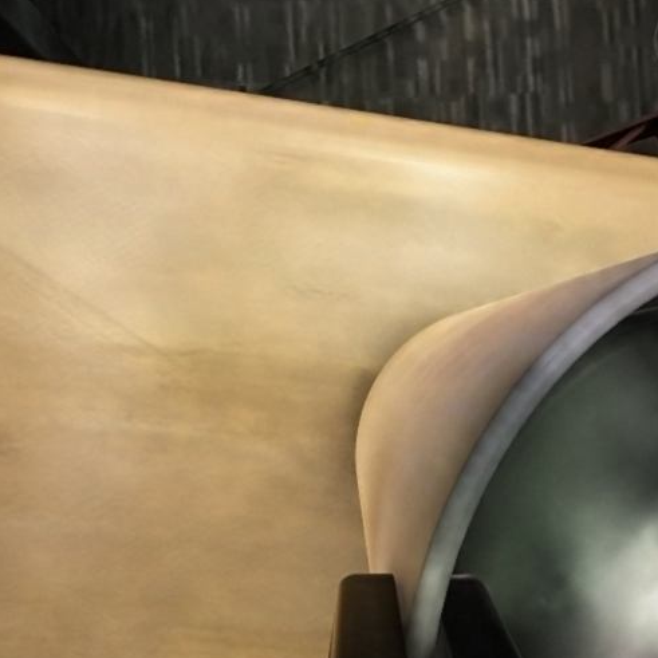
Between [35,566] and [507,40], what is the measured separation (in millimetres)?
1249

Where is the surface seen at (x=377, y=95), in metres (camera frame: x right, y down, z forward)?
(0.092, -0.445, 1.171)

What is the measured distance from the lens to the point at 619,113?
1.191 meters

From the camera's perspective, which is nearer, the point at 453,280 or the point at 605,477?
the point at 605,477

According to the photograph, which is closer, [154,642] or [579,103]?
[154,642]

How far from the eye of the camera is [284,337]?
0.185 m

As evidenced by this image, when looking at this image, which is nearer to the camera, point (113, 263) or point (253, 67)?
point (113, 263)

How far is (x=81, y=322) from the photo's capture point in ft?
0.595

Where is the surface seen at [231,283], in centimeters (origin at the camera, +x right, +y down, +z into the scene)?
(-2.8, -1.3, 18.3)

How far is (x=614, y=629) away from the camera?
8.2cm

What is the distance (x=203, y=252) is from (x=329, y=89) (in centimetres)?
107.6

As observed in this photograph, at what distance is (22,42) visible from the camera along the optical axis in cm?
81.7

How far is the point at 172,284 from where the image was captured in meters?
0.182

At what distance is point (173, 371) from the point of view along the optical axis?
183 millimetres

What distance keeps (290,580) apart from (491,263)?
0.110 metres

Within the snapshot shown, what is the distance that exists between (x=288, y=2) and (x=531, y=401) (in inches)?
49.81

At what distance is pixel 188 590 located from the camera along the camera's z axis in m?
0.187
